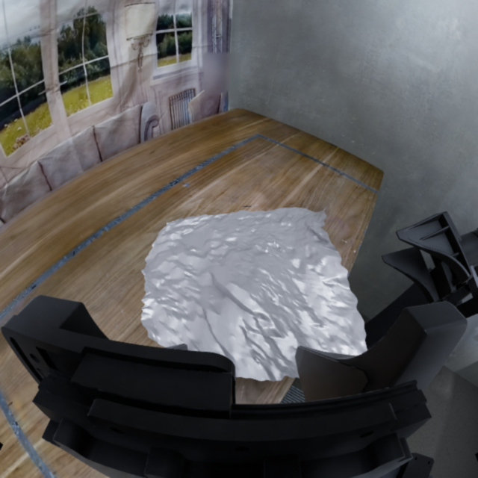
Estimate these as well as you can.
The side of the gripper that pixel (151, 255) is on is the left.
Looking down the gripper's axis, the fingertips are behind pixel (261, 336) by 79 mm.
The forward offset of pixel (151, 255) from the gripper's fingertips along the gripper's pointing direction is 183 mm.
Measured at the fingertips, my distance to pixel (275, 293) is 137 mm.
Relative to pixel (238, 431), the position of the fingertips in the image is higher.
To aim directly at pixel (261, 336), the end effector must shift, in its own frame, down.
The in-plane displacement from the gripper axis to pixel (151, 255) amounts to 132 mm to the left and 23 mm down.
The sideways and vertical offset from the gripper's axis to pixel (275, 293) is 38 mm to the right and 42 mm down.
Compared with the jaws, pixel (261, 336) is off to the right.
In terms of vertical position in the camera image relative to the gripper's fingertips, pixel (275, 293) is further up.
